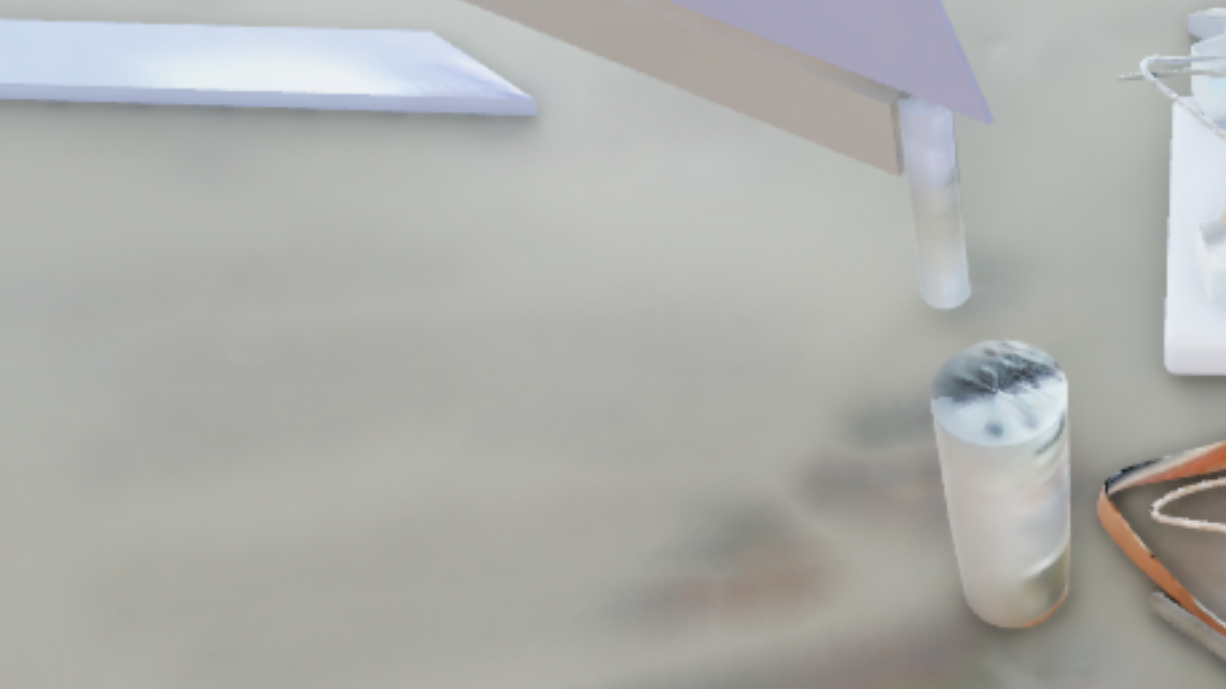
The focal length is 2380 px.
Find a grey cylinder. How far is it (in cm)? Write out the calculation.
Position in the image: (1015, 438)
Opposite edges: (944, 486), (1070, 481)
Apparent size = sqrt((1070 - 944)^2 + (486 - 481)^2) = 126 px
Real size ≈ 5.8 cm
Depth = focal length * real size / apparent size = 2380 * 5.8 / 126 = 109.6 cm
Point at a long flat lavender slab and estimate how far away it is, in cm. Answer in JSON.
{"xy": [427, 60], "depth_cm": 146.6}
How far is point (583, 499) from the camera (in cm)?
123.8
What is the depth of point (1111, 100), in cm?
141.7
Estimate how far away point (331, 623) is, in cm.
119.6
